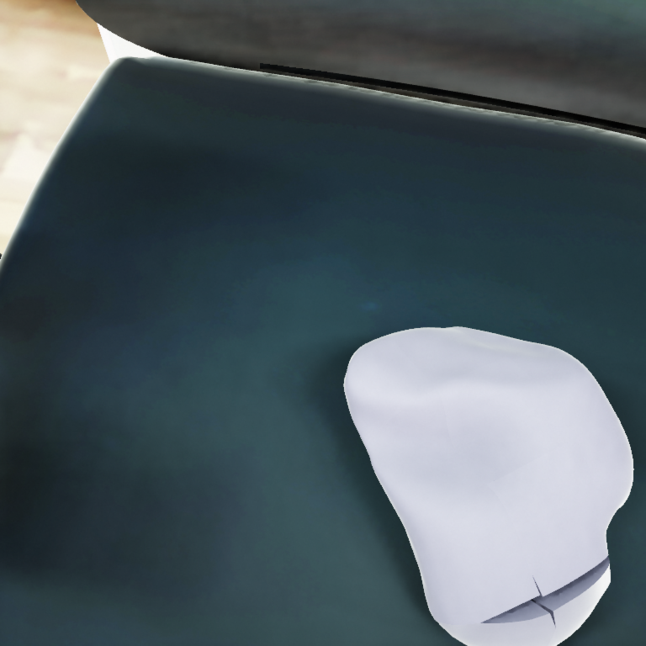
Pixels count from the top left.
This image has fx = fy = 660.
Query: Straight-line distance, the surface at (410,302) to the surface at (126,79)? Measure in cm.
Result: ~24.4 cm.
Query: What is the Euclidean distance between the surface at (539,283) and the surface at (486,456)? Measure in cm.
Result: ~15.7 cm.
Query: Which is nearest the camera out of the surface at (486,456) and the surface at (271,147)?
Result: The surface at (486,456).
Query: Next: depth of the surface at (314,448) minus depth of the surface at (424,435). Measure in cm.
Result: ~5.7 cm.
